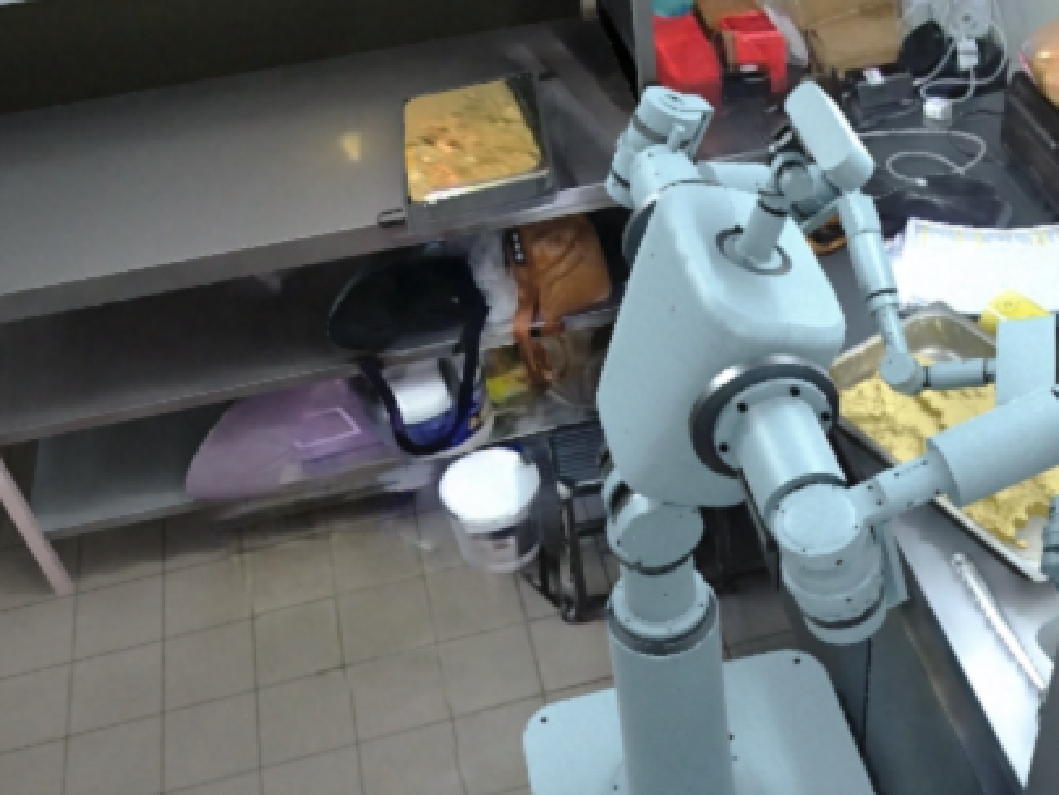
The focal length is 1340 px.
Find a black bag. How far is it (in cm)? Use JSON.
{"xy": [417, 304], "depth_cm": 286.6}
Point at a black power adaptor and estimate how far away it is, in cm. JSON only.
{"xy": [882, 98], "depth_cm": 280.3}
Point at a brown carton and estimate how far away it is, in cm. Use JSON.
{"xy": [858, 24], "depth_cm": 294.0}
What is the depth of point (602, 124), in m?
2.871
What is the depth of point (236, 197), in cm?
276.2
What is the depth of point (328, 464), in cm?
305.2
